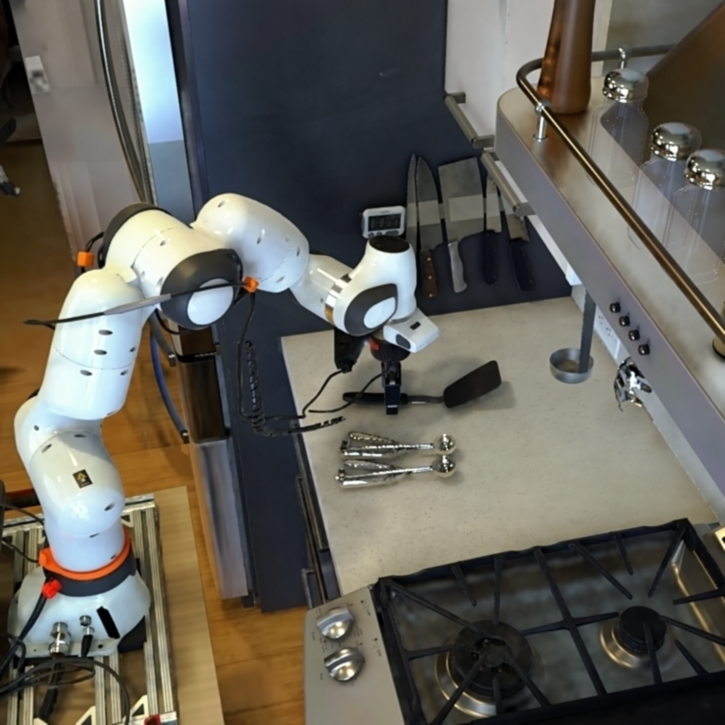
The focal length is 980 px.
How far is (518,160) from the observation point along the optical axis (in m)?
0.934

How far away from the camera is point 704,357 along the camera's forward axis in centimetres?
66.9

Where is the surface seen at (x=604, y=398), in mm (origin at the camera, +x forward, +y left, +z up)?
(1847, -456, -67)

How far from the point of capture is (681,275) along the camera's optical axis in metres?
0.686

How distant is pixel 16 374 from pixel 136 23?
204.1 centimetres

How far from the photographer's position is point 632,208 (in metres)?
0.758

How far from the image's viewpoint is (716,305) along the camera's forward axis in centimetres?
71.5

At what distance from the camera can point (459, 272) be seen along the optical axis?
6.482 ft

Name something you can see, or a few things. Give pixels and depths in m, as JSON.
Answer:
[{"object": "cleaver", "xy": [454, 184], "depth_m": 1.853}, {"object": "spatula", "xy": [472, 385], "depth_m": 1.826}, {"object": "steel refrigerator door", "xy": [146, 104], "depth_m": 1.668}]

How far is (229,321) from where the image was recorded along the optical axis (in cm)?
195.8

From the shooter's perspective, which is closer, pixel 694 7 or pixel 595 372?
pixel 694 7

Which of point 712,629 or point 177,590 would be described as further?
point 177,590

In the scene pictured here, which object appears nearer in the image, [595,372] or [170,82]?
[170,82]

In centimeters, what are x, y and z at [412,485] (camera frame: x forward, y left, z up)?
(168.4, -8.6, -21.1)

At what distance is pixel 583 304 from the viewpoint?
2.043m

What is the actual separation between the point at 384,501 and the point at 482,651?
0.329m

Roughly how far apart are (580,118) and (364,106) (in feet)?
2.726

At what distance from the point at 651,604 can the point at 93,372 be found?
91.2cm
